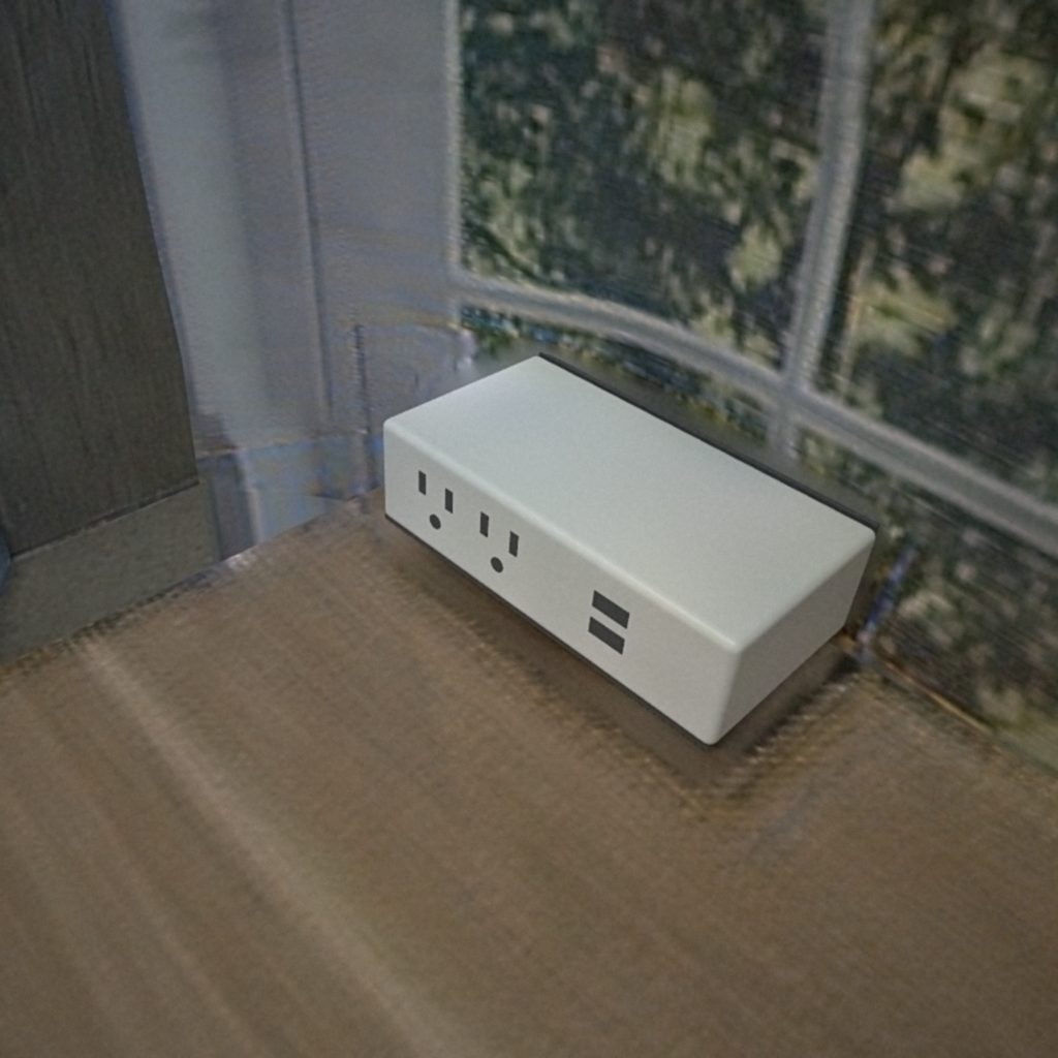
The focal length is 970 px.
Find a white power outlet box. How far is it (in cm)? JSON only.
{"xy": [760, 571], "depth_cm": 26.6}
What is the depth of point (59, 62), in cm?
128.5
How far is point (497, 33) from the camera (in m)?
0.304
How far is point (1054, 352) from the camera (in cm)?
22.8
